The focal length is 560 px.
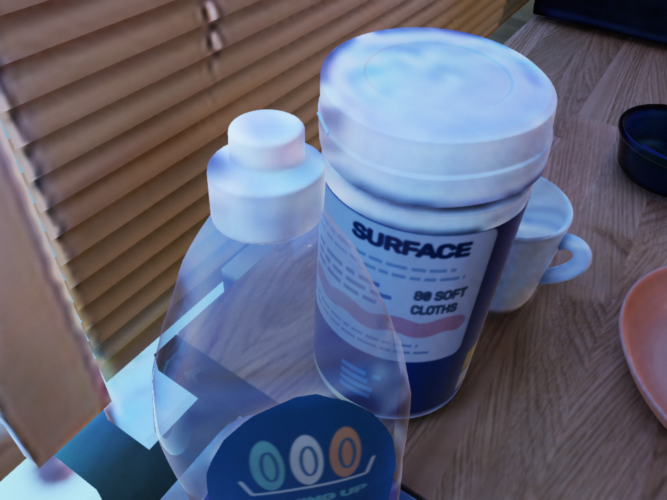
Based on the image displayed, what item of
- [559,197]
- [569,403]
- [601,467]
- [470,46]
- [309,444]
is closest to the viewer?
[309,444]

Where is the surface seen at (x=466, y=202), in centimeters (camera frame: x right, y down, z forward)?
(5.5, -1.9, 23.1)

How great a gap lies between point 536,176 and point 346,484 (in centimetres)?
15.3

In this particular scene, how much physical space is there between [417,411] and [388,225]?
0.149 metres

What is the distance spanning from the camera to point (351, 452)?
21.2 centimetres

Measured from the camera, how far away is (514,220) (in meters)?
0.258

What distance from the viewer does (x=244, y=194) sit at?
0.428ft

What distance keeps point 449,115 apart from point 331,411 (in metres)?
0.122

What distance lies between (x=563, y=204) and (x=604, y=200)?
6.78 inches

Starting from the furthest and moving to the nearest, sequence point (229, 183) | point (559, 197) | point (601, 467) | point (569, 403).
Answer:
point (559, 197), point (569, 403), point (601, 467), point (229, 183)

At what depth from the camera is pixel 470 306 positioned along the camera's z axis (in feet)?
0.941

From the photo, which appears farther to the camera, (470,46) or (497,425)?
(497,425)

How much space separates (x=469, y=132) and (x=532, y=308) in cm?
25.2

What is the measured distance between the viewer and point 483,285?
0.280 m

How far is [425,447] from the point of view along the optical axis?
0.343 metres

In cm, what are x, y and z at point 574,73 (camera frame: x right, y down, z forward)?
(31.2, -22.9, 73.1)

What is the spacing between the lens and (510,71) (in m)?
0.254

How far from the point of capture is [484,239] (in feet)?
0.828

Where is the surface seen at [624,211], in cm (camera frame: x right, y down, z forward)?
(27.0, -3.6, 52.3)

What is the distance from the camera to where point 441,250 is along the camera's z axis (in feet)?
0.821

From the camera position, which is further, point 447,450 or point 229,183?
point 447,450

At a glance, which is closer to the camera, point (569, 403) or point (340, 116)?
point (340, 116)

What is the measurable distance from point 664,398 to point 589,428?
0.166 feet
